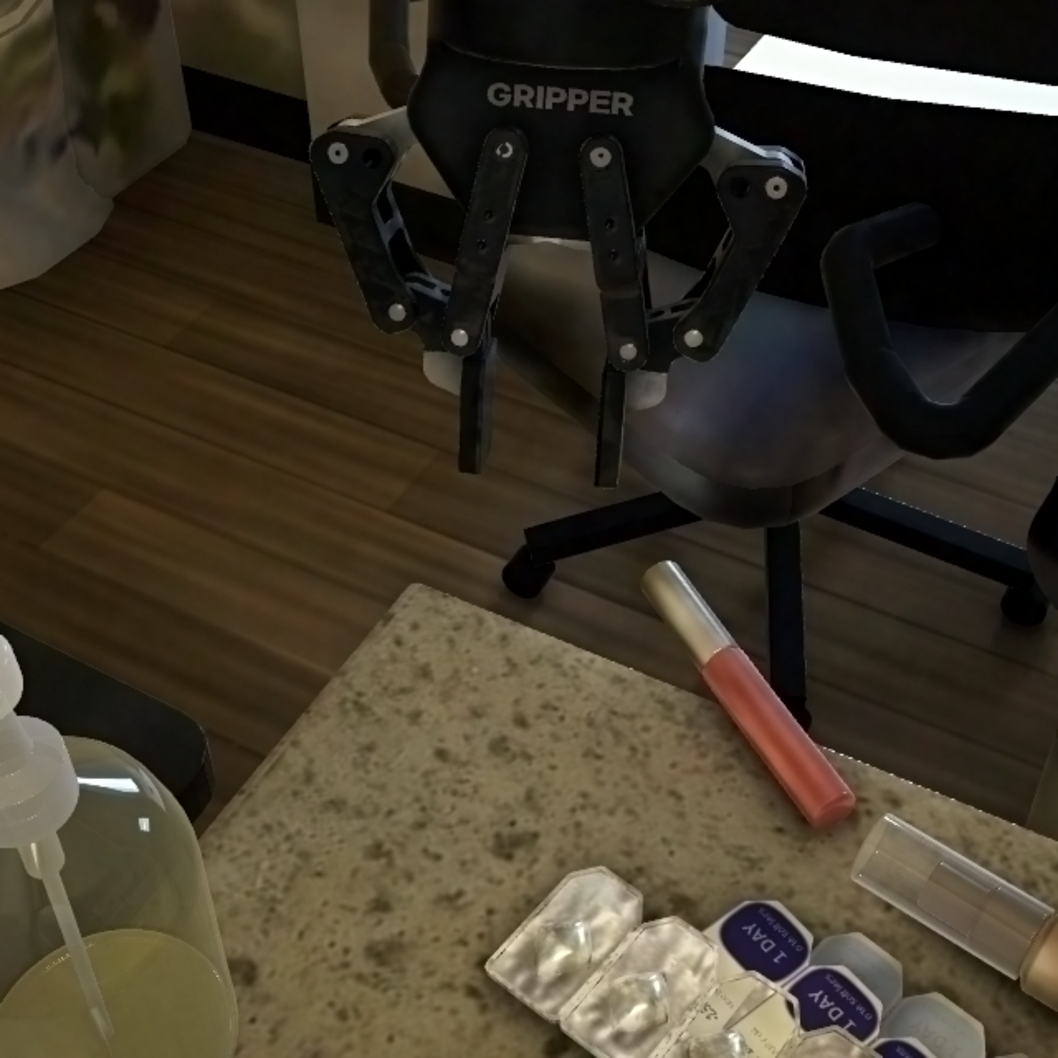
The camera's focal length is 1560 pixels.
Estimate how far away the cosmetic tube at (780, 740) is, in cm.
55.2
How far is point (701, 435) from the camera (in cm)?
132.5
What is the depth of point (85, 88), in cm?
219.4
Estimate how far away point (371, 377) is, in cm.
205.0
